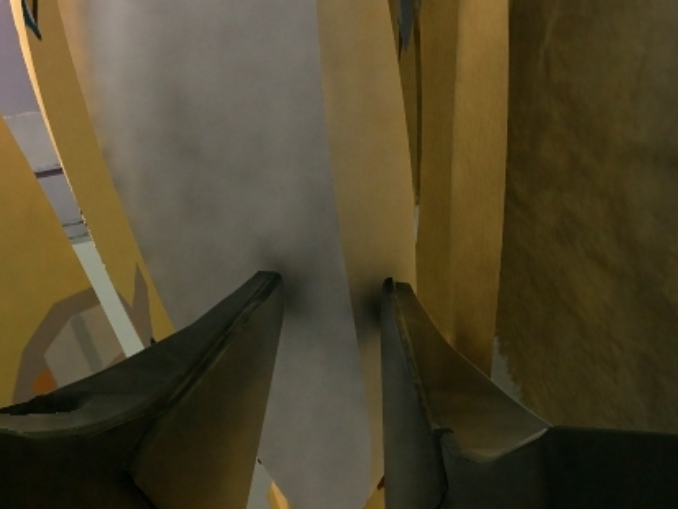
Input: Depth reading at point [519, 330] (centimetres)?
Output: 16.2 centimetres
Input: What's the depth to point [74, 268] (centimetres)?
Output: 20.5 centimetres
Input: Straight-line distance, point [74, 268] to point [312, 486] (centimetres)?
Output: 9.6 centimetres
